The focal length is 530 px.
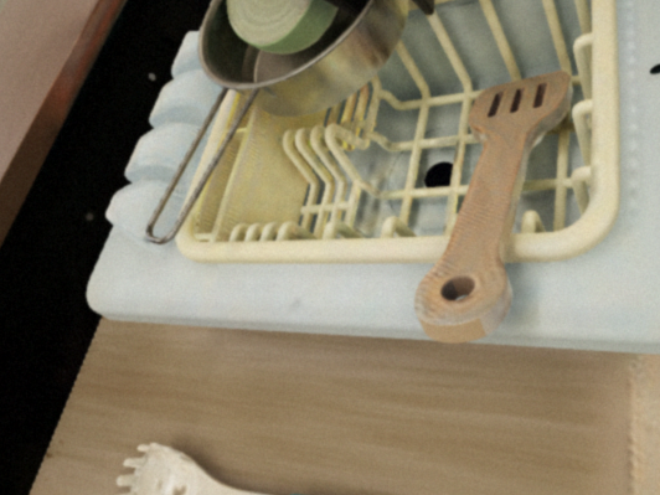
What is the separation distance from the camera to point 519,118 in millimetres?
204

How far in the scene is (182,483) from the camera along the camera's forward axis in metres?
0.302

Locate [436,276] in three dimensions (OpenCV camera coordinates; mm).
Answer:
(30, 8, 147)

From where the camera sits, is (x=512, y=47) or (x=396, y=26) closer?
(x=396, y=26)

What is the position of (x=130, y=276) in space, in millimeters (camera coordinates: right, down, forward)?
(-89, 12, 265)

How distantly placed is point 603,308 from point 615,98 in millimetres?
69

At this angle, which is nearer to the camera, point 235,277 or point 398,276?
point 398,276

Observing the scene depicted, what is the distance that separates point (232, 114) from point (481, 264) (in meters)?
0.168

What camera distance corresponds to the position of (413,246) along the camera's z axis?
0.177m

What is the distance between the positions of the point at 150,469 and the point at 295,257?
0.177 meters

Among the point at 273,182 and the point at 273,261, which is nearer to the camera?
the point at 273,261

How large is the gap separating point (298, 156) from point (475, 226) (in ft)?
0.415

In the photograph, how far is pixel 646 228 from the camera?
143 millimetres

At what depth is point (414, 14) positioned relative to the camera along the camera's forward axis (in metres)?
0.243

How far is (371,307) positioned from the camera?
0.185 meters

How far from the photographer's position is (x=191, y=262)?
9.68 inches

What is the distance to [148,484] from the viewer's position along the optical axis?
0.312m

